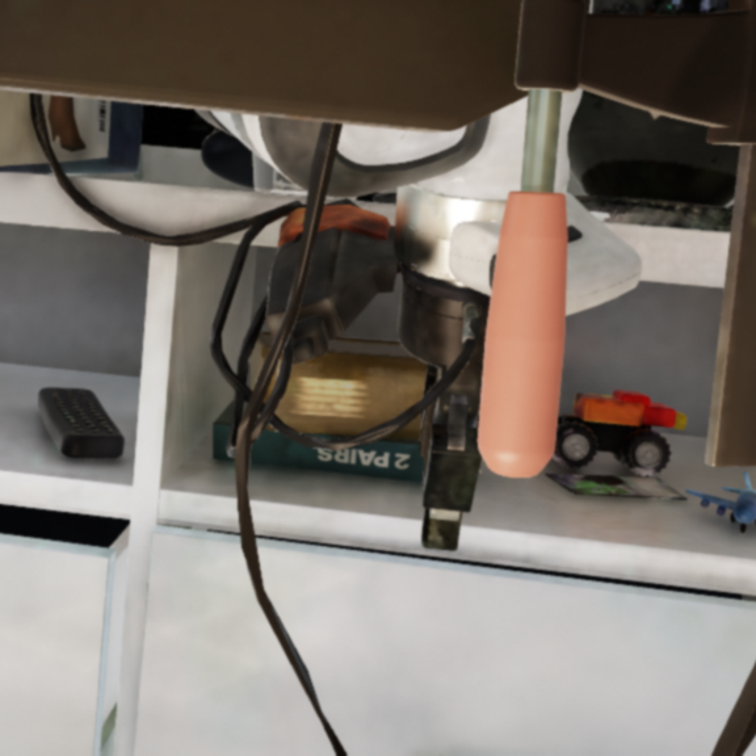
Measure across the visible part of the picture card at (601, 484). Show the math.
Actual span ≈ 9.6 cm
Edge pixels: (555, 482), (673, 488)
Apparent span = √((673 − 555)² + (488 − 482)²) = 118 px
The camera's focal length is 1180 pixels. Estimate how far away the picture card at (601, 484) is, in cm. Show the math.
Distance = focal length × actual span / apparent span = 1180 × 9.6 / 118 = 96.0 cm
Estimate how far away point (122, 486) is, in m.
0.807
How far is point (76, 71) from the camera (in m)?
0.352
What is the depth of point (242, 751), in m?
0.796
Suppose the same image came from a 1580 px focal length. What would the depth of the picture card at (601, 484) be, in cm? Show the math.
Distance = focal length × actual span / apparent span = 1580 × 9.6 / 118 = 128.5 cm
